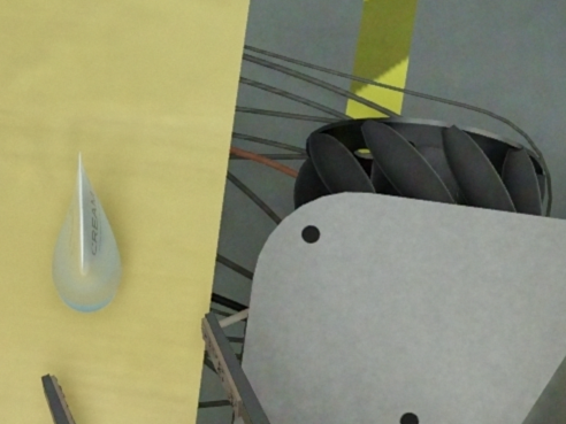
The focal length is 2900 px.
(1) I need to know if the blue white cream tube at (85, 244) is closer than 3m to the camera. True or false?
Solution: True.
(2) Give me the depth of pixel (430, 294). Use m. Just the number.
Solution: 1.90
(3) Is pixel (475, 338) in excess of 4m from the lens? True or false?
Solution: False.
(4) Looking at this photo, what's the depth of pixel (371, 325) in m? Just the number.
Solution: 1.90
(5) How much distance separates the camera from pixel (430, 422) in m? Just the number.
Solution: 1.88
